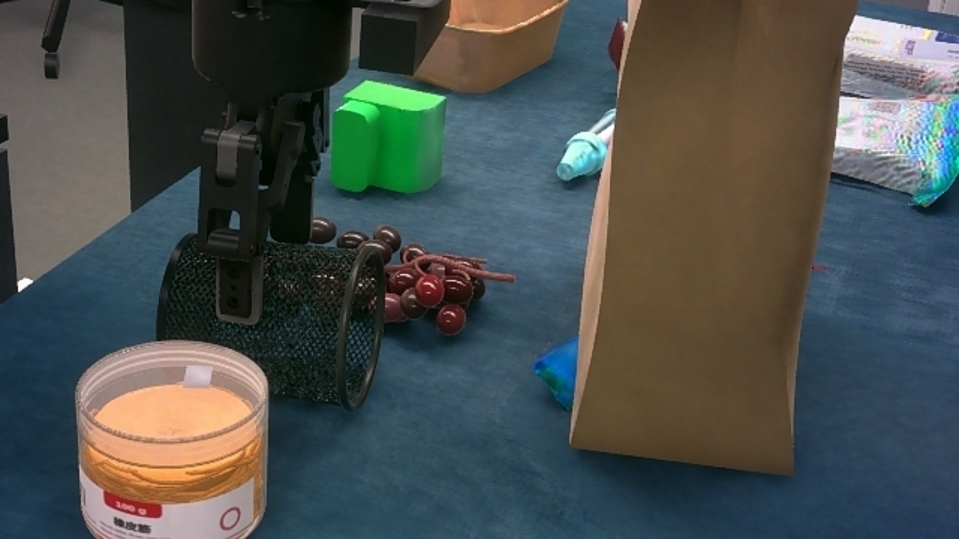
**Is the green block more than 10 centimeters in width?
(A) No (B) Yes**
A

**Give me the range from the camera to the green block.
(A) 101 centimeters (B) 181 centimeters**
A

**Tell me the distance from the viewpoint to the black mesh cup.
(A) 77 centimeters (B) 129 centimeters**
A

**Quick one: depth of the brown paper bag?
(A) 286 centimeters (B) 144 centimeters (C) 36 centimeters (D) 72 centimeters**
D

